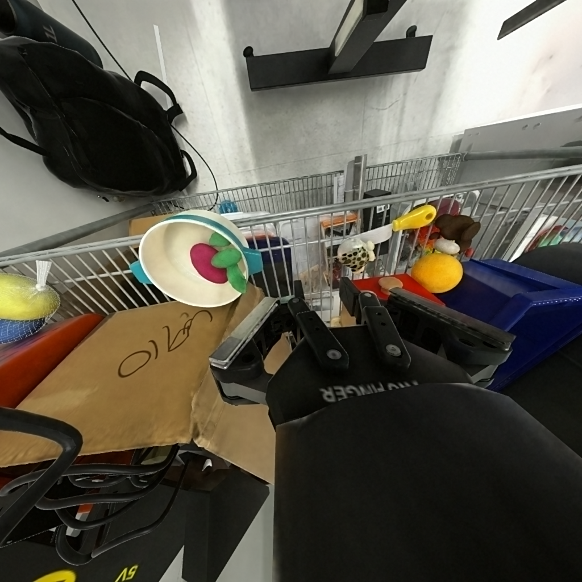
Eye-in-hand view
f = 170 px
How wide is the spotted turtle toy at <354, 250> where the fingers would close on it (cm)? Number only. 4.9
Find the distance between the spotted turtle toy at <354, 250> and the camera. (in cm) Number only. 25.6
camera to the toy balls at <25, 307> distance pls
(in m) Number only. 0.247
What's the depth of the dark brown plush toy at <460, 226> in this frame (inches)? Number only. 9.8
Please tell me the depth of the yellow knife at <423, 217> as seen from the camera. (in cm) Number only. 24.5
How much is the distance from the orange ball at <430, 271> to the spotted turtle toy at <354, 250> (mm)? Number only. 127
